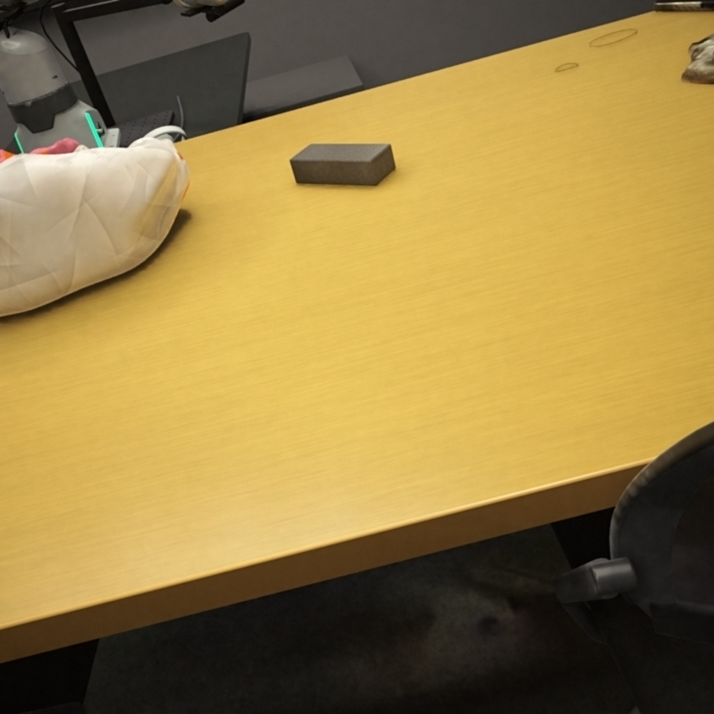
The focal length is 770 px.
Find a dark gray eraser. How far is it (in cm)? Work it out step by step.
Position in the image: (340, 164)
Endpoints: (290, 164), (395, 164)
Apparent span = 395 - 290 = 105 px
Real span ≈ 12.9 cm
Distance = focal length · real span / apparent span = 770 · 12.9 / 105 = 94.6 cm
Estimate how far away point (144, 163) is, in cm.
81.9
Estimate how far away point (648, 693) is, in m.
0.608
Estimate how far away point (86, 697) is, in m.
1.624
